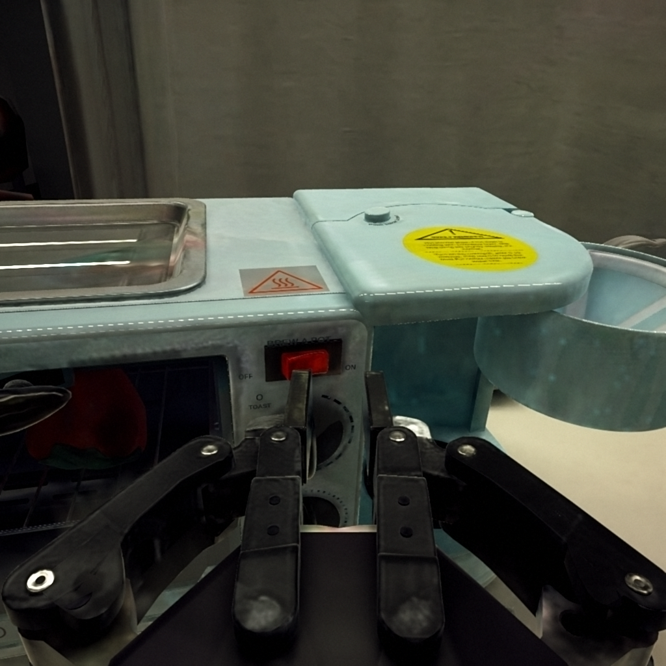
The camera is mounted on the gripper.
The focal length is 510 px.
To center on the silver tray at [39, 231], the arm must translate left.
To bring the jaws onto the silver tray at [39, 231] vertically in the wrist view, the gripper should travel 0.030 m up.
The straight-line distance between the gripper tips and point [354, 270] is 0.057 m.
Measured from the fingertips, point [265, 307] is 0.043 m away.
The range from the camera to the silver tray at [39, 231] is 0.291 m.
